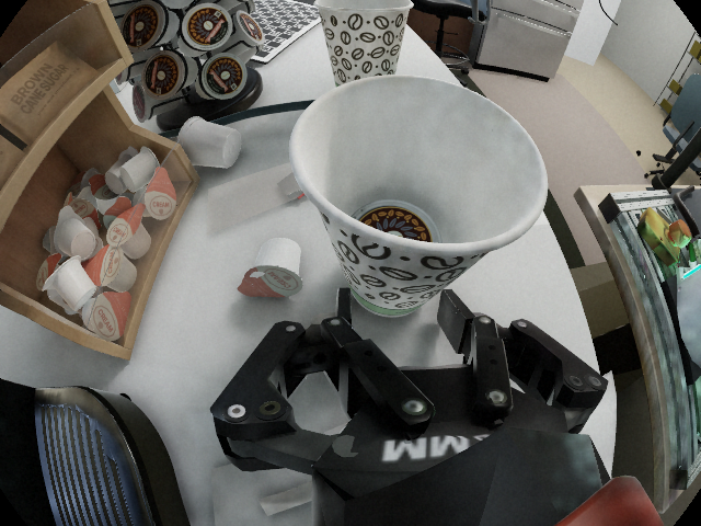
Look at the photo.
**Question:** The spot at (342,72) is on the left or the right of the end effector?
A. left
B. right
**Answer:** A

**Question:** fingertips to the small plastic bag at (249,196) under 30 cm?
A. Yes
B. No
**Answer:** A

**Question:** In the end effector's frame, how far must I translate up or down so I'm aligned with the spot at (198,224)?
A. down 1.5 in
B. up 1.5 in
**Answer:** B

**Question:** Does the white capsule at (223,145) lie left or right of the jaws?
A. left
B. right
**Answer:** A

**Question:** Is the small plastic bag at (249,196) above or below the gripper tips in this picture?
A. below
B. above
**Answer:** B

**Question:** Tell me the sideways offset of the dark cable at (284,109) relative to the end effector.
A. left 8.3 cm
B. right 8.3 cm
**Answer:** A

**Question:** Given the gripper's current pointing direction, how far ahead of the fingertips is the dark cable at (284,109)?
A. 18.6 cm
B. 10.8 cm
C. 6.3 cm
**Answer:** B

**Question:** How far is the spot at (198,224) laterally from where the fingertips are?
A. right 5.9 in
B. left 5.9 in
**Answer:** B

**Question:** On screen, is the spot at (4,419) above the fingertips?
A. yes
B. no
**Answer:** B

